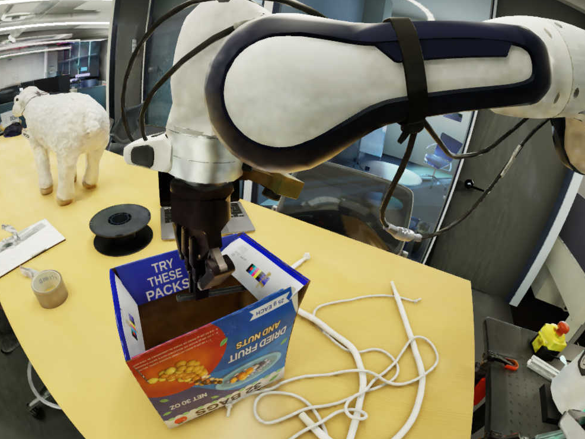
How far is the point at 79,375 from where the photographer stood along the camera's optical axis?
1.278 ft

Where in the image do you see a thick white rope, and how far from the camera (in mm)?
[334, 334], 584 mm

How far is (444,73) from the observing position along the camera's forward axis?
0.451 ft

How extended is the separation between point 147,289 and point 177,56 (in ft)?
1.097

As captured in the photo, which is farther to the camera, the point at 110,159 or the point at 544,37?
the point at 110,159

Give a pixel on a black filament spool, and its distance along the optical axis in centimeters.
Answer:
[127,234], 70.3 centimeters

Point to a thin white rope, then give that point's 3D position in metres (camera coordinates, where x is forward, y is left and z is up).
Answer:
(317,406), at (0.433, -0.044, -0.327)

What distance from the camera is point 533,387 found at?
17.04 inches

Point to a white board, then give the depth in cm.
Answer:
(10, 254), 58.8 cm

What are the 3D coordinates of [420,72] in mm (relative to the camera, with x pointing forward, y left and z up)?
(134, -70, 80)

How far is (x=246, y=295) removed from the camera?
0.536m

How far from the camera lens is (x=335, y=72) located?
5.33 inches

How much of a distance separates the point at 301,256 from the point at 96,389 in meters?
0.643

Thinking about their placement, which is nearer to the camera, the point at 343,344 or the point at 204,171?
the point at 204,171

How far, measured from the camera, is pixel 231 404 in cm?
42.0

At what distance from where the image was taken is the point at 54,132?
0.727m

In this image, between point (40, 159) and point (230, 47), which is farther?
point (40, 159)

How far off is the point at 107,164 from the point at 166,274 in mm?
1249

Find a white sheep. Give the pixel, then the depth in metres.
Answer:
[59, 133], 0.729 metres

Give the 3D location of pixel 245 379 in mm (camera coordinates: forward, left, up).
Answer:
(414, 76, -257)

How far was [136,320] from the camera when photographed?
1.148 feet

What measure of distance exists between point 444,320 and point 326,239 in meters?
0.456
